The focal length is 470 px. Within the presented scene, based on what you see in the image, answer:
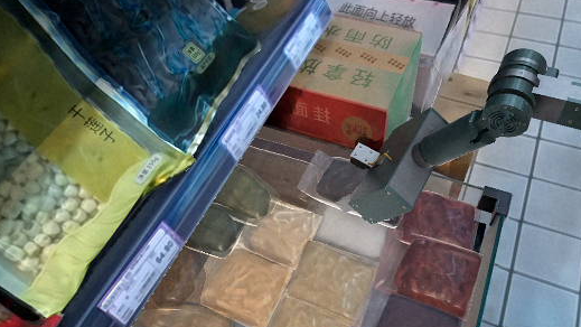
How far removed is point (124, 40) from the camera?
45.1 cm

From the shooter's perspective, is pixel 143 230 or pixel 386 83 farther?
pixel 386 83

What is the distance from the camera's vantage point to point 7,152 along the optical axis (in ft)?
1.26

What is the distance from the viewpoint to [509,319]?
58.39 inches

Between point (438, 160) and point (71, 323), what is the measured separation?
42.1 cm

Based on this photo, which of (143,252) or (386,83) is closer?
(143,252)

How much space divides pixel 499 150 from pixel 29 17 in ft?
6.01

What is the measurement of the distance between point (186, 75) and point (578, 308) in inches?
59.63

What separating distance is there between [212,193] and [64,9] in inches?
9.07

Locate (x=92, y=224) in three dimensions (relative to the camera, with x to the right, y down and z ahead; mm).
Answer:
(-179, 55, 421)

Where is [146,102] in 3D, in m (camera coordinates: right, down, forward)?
(-0.147, -0.062, 0.476)

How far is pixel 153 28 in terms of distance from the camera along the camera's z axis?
0.47m

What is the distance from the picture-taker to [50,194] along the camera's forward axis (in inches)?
15.98

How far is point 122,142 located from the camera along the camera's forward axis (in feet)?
1.48

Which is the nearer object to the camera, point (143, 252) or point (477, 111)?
point (143, 252)

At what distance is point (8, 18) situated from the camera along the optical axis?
1.247 ft

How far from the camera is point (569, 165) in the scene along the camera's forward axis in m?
1.83
